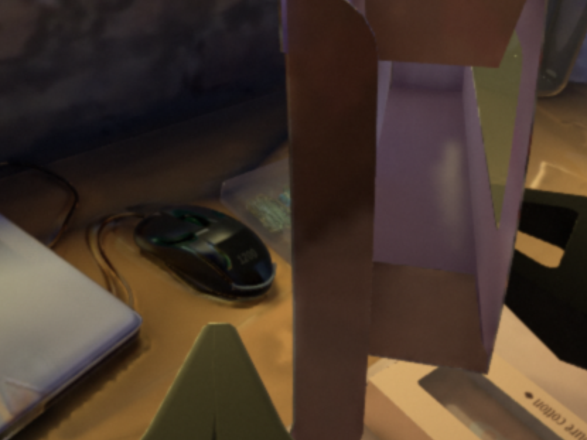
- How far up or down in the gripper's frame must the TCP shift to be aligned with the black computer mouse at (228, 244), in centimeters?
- 23.2 cm down.
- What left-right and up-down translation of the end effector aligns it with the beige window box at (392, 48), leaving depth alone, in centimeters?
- 3.4 cm right, 3.7 cm up.
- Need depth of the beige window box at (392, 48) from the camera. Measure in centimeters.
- About 13.0 cm.
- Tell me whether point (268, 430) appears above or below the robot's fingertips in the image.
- Below.
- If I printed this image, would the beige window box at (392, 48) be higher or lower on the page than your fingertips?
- Higher.
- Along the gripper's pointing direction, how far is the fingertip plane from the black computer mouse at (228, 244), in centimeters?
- About 36.0 cm.
